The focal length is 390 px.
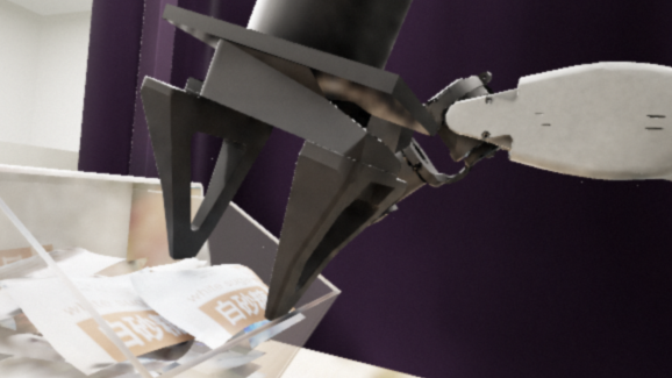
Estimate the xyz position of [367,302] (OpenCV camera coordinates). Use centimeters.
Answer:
(12.8, 45.4, 155.8)

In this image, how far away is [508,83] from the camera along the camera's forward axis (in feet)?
4.64

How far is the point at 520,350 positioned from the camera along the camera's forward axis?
1.38 meters

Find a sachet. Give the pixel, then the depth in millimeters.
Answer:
(74,266), 163 millimeters

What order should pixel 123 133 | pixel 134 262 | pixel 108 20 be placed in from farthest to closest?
pixel 123 133 → pixel 108 20 → pixel 134 262

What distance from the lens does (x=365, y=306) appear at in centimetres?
156.0

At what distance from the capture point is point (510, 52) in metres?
1.42

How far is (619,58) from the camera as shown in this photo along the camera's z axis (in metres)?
1.31

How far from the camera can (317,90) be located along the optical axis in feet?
0.42

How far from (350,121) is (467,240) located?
1.43 metres

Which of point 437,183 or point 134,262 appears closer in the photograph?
point 134,262

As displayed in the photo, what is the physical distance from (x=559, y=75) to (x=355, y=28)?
25.1 centimetres

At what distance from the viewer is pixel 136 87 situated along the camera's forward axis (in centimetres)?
163.0

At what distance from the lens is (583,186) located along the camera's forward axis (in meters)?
1.33

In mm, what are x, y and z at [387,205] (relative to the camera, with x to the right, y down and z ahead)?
(23, 7, 173)

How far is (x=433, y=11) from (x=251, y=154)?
1.52 metres

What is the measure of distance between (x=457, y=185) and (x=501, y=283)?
382mm

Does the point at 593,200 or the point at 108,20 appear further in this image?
the point at 108,20
